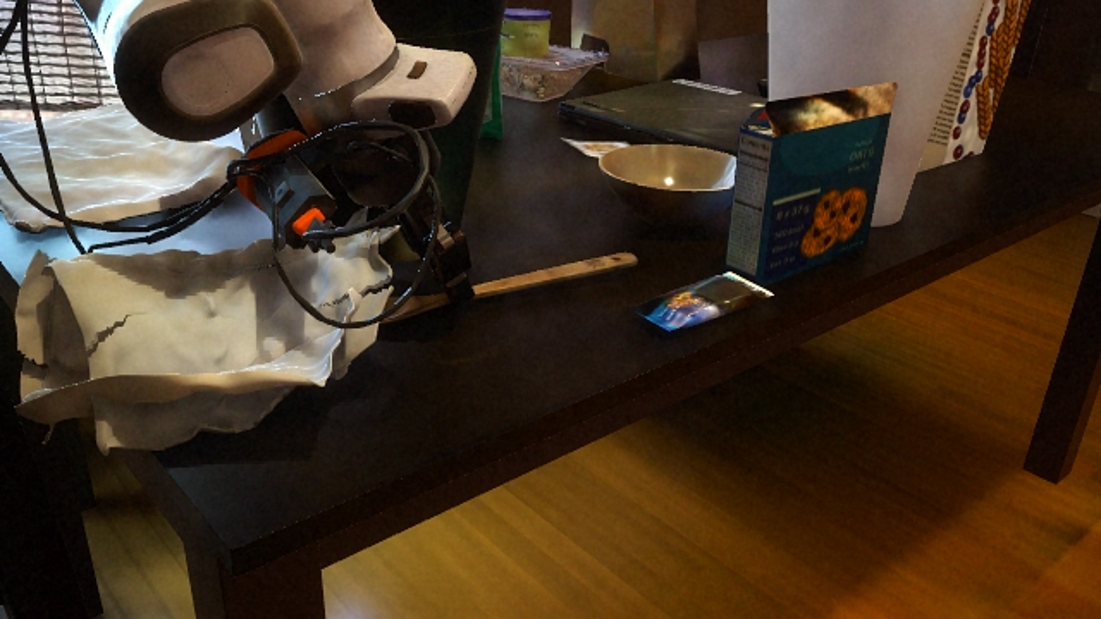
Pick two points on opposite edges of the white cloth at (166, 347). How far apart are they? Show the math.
Real size ≈ 24.8 cm
Edges: (25, 354), (376, 338)
Apparent size = √((376 − 25)² + (354 − 338)²) = 351 px
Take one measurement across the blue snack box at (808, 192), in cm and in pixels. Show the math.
Real size ≈ 17.0 cm
Edges: (800, 271), (820, 93)
Apparent size = √((820 − 800)² + (271 − 93)²) = 179 px
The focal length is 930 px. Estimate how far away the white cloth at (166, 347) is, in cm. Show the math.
Depth = focal length × real size / apparent size = 930 × 24.8 / 351 = 65.7 cm
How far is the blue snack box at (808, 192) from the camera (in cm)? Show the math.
Depth = focal length × real size / apparent size = 930 × 17.0 / 179 = 88.3 cm
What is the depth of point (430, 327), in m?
0.771
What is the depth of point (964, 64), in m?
1.178
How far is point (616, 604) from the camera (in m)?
1.544
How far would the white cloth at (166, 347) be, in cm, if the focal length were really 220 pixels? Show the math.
Depth = focal length × real size / apparent size = 220 × 24.8 / 351 = 15.5 cm
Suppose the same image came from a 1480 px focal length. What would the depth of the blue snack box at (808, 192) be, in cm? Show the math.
Depth = focal length × real size / apparent size = 1480 × 17.0 / 179 = 140.6 cm
